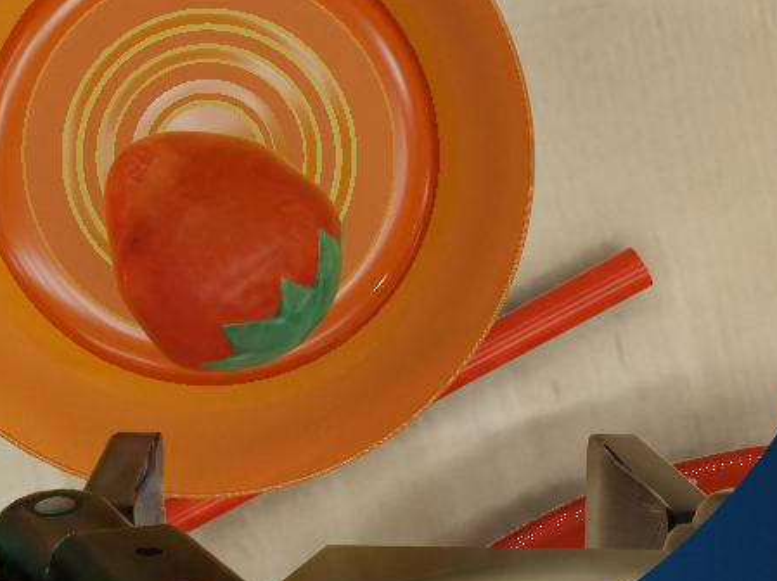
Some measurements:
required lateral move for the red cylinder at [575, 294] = right
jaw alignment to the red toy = 1.4 cm to the left, 2.5 cm up
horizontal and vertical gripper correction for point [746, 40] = 8.6 cm to the right, 6.7 cm up
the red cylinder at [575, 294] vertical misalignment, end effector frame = 1.4 cm up
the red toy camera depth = 23.5 cm
